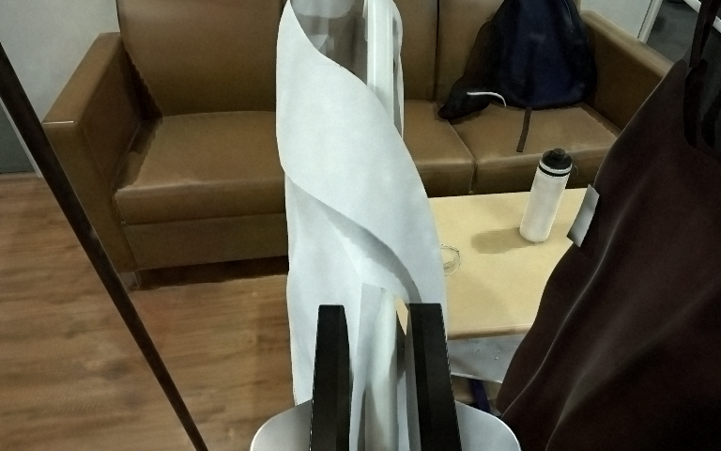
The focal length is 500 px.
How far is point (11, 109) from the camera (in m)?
0.43
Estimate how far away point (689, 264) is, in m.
0.41
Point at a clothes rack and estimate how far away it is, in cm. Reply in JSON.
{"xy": [111, 281], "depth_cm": 59.8}
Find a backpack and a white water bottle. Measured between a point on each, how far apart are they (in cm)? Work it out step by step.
Backpack: at (554, 69), depth ~ 183.7 cm
White water bottle: at (544, 200), depth ~ 124.6 cm
Gap in the image plane ~ 57.3 cm
Depth gap = 183.7 - 124.6 = 59.1 cm
Distance = sqrt(gap in the image plane**2 + depth gap**2) = sqrt(57.3**2 + 59.1**2) = 82.3 cm
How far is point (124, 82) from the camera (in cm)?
176.0
